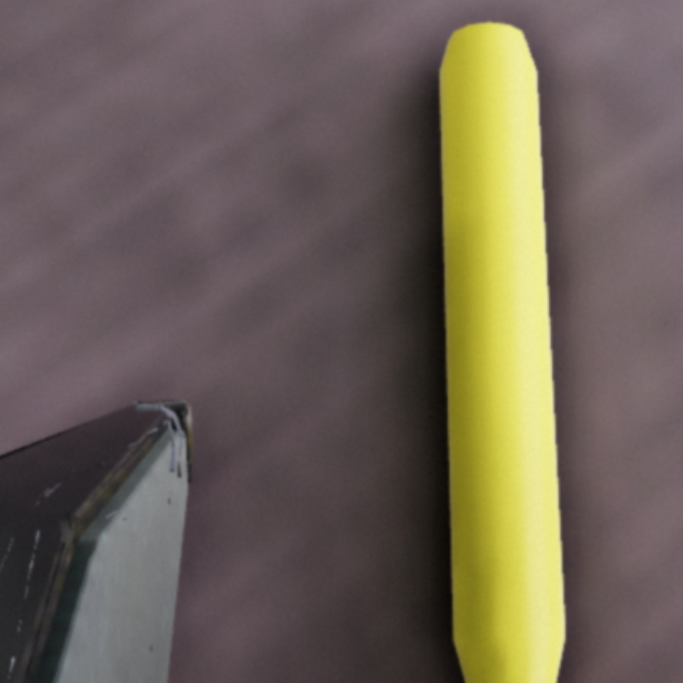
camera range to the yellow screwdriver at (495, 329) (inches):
4.6
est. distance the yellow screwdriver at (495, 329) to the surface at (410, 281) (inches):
0.5
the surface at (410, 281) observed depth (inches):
5.0
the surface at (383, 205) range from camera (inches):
5.0
